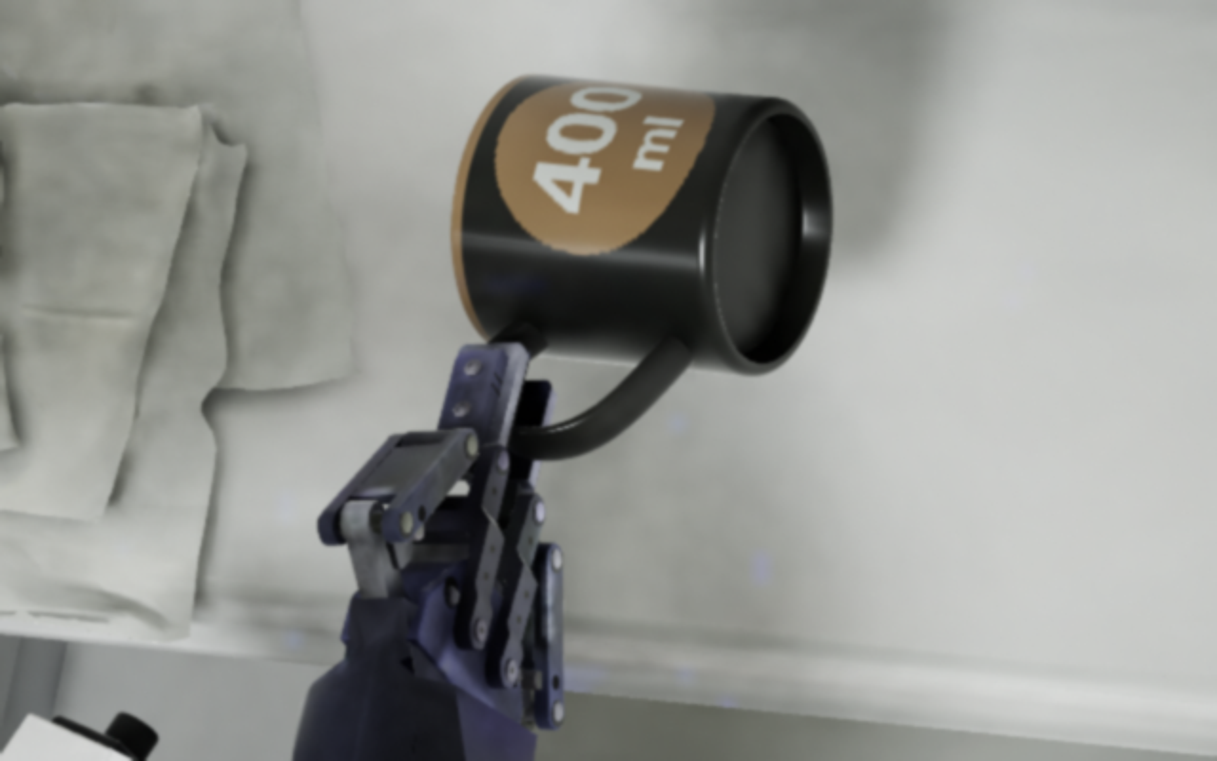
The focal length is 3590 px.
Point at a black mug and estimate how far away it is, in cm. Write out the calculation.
Pixel: (666, 269)
Edge pixels: (452, 268), (828, 268)
Size in the image = 828 - 452 = 376 px
Real size ≈ 12.2 cm
Depth = focal length × real size / size in the image = 3590 × 12.2 / 376 = 116.5 cm
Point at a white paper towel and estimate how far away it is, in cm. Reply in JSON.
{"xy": [69, 328], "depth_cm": 121.6}
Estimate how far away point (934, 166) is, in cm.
126.3
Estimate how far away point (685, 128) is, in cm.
109.4
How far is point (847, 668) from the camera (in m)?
1.172
